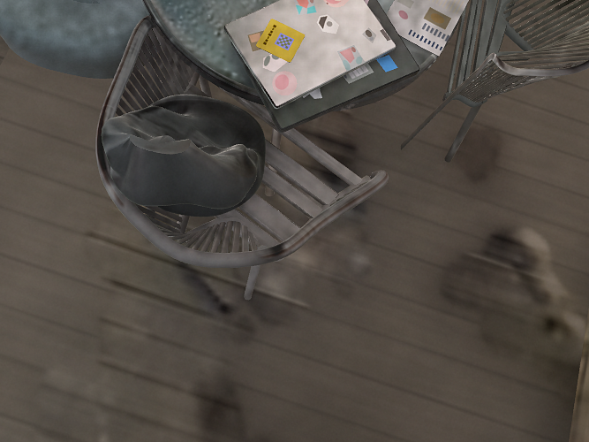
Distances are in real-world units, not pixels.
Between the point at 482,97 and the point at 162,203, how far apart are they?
971 millimetres

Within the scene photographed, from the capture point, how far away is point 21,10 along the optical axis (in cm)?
168.0

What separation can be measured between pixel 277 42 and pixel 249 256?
461 millimetres

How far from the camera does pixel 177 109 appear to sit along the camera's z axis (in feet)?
4.244

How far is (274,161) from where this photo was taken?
4.902 feet

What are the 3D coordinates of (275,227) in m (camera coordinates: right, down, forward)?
(-0.049, 0.017, 1.450)

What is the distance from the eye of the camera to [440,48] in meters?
1.315

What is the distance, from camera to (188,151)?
970 millimetres

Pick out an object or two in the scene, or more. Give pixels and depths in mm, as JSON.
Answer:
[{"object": "white paper sheet", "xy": [429, 21], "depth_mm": 1333}, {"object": "white stickered slab", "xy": [328, 42], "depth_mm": 1223}, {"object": "chair", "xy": [474, 95], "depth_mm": 1564}, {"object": "small yellow card", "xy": [286, 42], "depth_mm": 1206}]

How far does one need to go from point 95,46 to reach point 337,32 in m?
0.851

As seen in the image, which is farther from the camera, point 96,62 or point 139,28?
point 96,62

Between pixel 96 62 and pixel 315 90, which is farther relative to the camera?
pixel 96 62

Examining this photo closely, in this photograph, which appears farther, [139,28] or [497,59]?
[497,59]

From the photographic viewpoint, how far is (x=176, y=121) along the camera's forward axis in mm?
1165

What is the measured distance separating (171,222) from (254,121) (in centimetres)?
31.0

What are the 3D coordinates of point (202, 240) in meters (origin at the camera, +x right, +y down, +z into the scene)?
(-0.201, 0.041, 1.250)

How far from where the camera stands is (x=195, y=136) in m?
1.166

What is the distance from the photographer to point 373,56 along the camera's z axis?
1.231 metres
